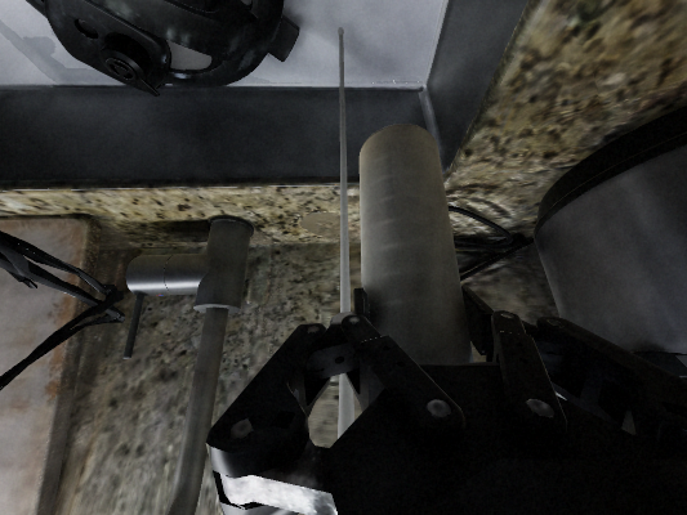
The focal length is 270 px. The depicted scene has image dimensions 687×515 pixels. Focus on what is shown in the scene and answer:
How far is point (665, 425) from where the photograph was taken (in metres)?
0.061

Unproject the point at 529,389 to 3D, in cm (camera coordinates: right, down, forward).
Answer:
(5.0, 3.5, 6.7)

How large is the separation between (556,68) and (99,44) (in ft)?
1.192

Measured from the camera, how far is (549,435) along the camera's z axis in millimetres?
57

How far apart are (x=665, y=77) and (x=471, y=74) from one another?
5.11 inches

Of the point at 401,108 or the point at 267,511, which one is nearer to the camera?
the point at 267,511

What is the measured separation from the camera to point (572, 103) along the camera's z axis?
18.6 cm

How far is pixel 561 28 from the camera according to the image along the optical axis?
145mm

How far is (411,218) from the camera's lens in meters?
0.148

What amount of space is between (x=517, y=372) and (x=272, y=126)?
32.5 centimetres

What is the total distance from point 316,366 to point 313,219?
24.0 cm

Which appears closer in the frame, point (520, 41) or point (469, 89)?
point (520, 41)

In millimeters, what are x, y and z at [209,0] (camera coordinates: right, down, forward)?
(-102, -200, 217)

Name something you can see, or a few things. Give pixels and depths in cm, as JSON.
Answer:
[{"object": "faucet spout", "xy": [199, 422], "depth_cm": 25.3}, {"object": "black power cord", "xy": [516, 241], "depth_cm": 35.5}, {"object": "faucet handle", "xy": [142, 277], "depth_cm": 30.2}]

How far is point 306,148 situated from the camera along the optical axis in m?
0.294

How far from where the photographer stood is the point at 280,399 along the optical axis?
0.078 meters

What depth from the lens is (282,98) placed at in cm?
33.1

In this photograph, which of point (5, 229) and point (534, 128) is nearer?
point (534, 128)
